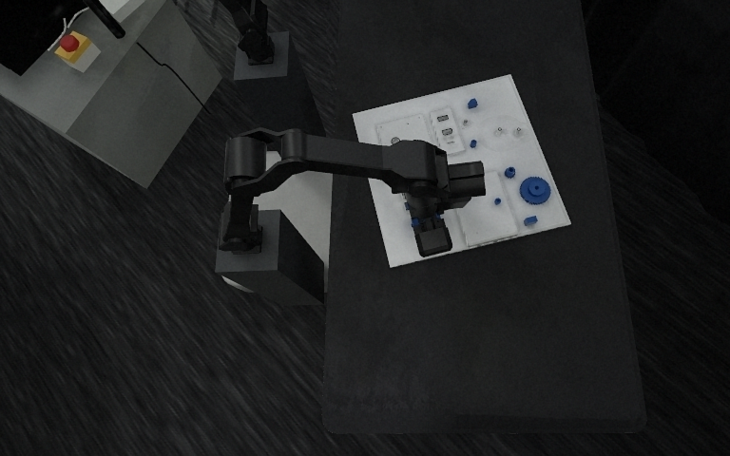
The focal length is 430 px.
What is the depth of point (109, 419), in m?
1.590
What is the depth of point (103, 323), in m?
1.709
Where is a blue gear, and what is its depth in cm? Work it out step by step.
Pixel: (536, 191)
Opposite edges: (524, 180), (545, 201)
Size in the image = sqrt((545 - 524)^2 + (201 - 180)^2) = 30 px
Real size ≈ 6.2 cm
Depth = focal length * real size / size in the image = 430 * 6.2 / 30 = 88.9 cm
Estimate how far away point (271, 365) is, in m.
1.592
